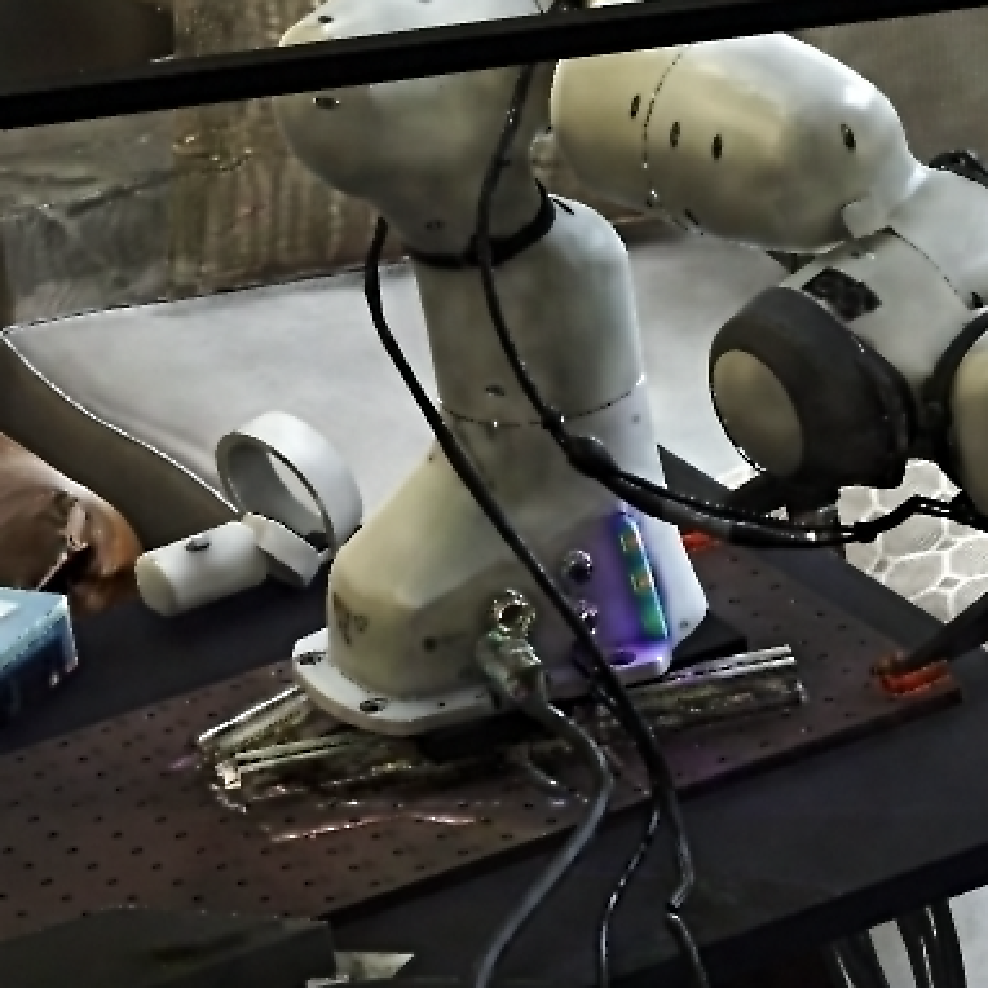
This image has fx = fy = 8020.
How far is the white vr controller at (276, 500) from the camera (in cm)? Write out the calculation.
Real size ≈ 11.5 cm
Opposite edges: (206, 602), (320, 437)
Apparent size = √((320 − 206)² + (602 − 437)²) = 201 px
Depth = focal length × real size ÷ apparent size = 8020 × 11.5 ÷ 201 = 458.9 cm
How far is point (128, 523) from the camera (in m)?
5.634
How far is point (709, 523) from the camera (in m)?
4.055
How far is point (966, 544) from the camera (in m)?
4.925
